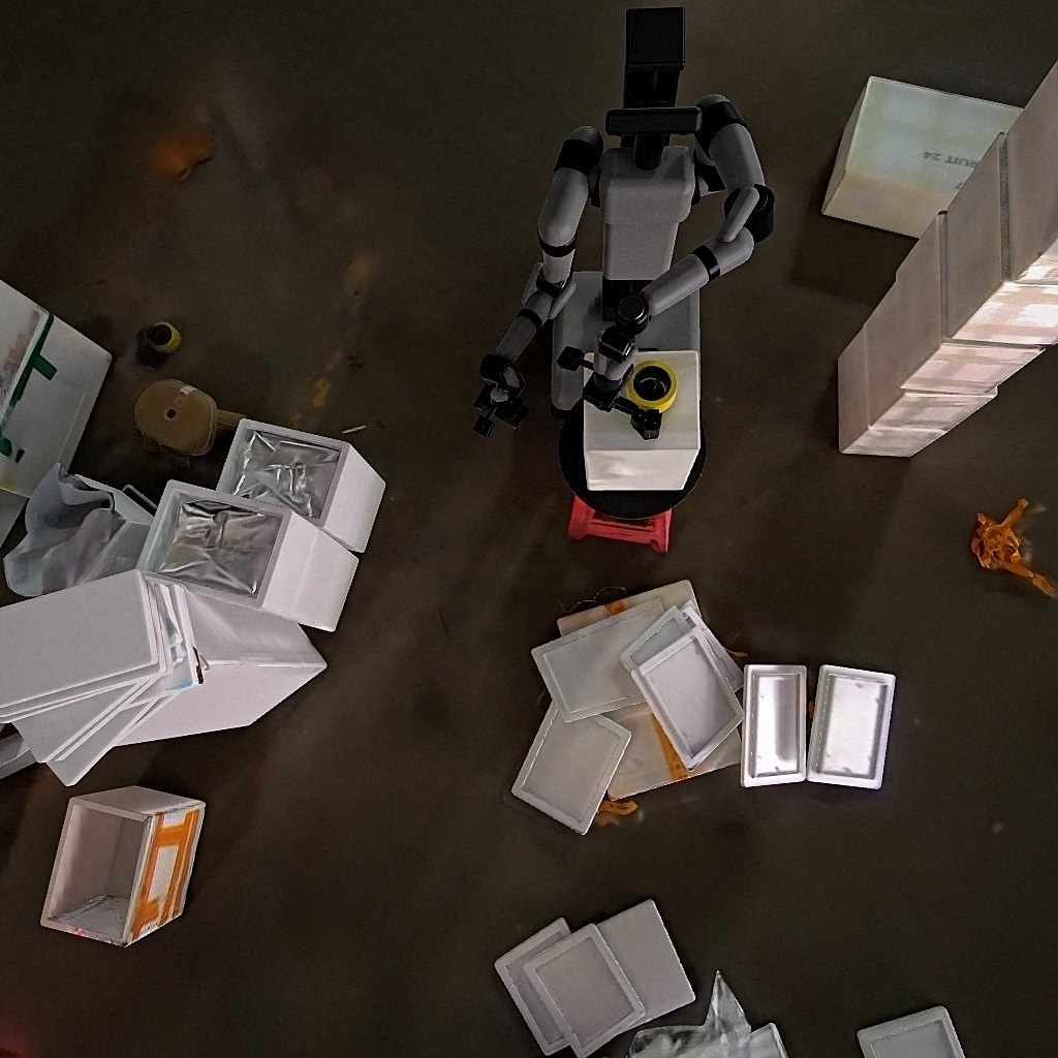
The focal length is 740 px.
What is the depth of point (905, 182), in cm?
237.2
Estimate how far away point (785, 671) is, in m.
2.260
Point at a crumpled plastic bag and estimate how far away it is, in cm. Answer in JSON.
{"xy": [41, 567], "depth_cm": 215.6}
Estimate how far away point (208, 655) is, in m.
1.679
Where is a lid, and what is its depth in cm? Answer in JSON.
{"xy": [867, 706], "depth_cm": 225.7}
